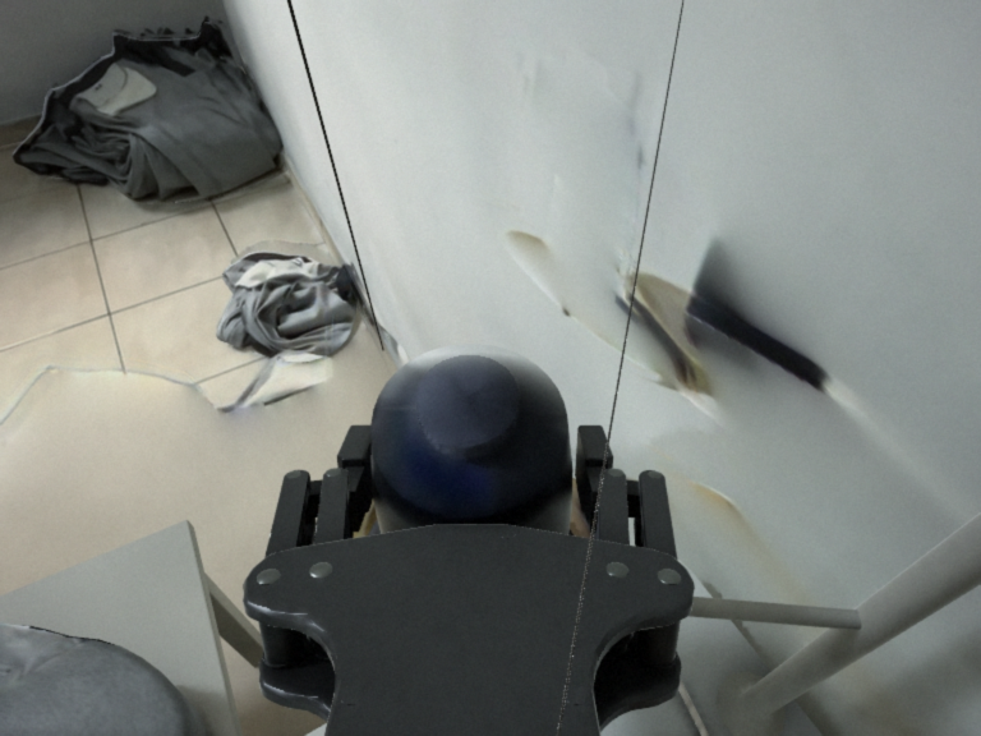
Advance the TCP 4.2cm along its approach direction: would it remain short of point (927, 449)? yes
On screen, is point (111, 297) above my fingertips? yes
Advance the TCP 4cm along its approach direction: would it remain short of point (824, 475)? yes
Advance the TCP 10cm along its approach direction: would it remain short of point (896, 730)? no
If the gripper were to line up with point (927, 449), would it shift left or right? right
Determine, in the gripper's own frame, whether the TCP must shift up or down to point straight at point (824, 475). down
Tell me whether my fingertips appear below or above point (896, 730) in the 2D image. above
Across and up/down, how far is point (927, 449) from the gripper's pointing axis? right 18.1cm / down 3.1cm
